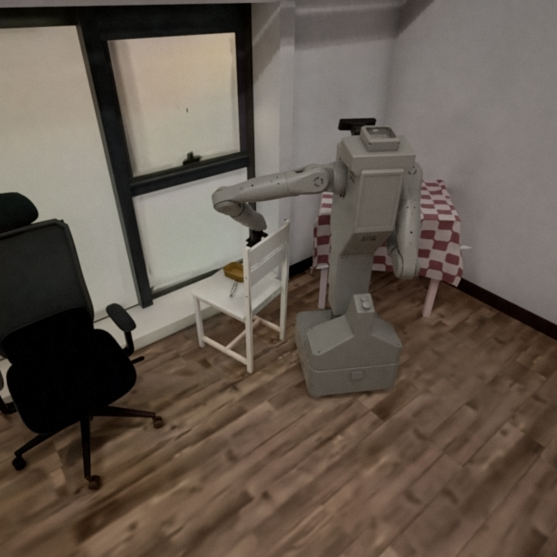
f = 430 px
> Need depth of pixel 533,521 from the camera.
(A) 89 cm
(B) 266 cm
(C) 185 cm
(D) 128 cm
C
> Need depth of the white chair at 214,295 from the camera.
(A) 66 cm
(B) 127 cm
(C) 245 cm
C
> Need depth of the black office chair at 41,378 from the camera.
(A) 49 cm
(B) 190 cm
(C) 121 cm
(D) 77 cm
B
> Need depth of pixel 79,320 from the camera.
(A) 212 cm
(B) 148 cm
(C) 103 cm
A
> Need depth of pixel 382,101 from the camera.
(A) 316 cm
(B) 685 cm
A
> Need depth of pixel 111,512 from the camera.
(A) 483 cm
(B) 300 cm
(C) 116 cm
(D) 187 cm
D
